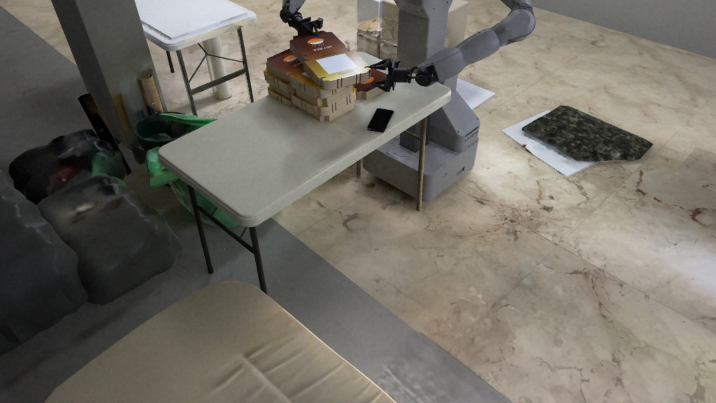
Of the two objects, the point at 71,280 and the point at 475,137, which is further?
the point at 475,137

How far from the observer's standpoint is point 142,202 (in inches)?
104.20

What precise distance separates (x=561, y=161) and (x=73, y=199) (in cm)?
272.5

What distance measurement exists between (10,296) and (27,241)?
0.256 m

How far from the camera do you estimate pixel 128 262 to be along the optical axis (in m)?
2.436

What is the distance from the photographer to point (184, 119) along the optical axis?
106.59 inches

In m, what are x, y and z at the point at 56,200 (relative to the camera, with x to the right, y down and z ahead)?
(-1.472, -0.005, 2.635)

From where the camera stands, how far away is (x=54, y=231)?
240.6 cm

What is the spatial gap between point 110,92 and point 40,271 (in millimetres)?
1161

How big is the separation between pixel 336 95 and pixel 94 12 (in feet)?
4.612

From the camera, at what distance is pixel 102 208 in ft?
8.449

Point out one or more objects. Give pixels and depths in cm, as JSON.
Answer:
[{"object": "wrapped package", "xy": [367, 22], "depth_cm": 392.5}, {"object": "paper sheet", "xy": [571, 164], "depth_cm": 328.4}, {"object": "black phone", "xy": [381, 117], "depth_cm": 231.3}, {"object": "dark speckled slab", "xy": [556, 133], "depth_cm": 346.5}]

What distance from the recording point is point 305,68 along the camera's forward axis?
2.249m

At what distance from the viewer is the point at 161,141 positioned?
2.904 meters

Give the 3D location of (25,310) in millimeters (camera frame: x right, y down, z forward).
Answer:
(-1354, 446, 2198)

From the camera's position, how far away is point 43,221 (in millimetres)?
2402

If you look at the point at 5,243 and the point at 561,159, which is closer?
the point at 5,243
